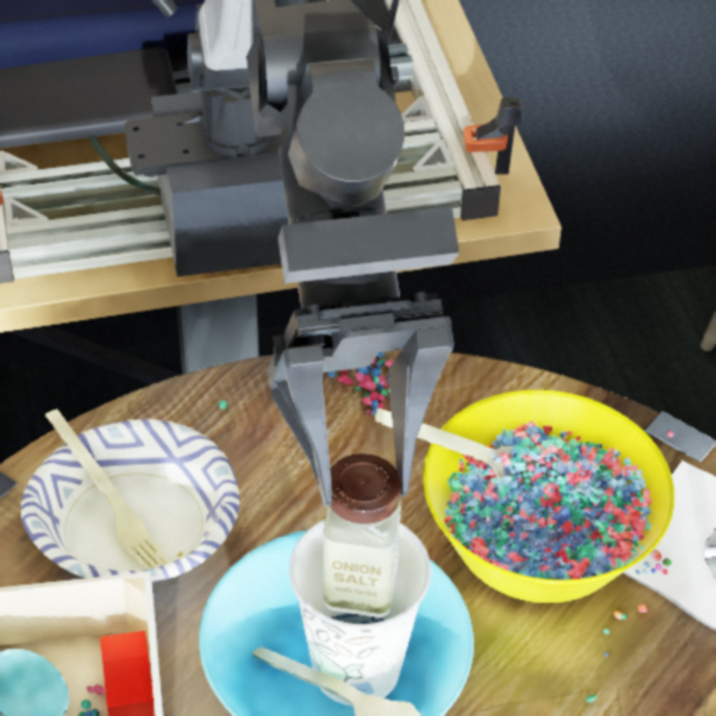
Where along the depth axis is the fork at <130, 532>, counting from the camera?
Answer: 1.22 m
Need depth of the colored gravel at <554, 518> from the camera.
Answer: 1.20 m
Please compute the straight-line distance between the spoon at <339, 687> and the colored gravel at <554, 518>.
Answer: 0.21 m
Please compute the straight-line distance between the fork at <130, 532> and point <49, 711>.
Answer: 0.16 m
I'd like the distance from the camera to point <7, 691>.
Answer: 1.12 m
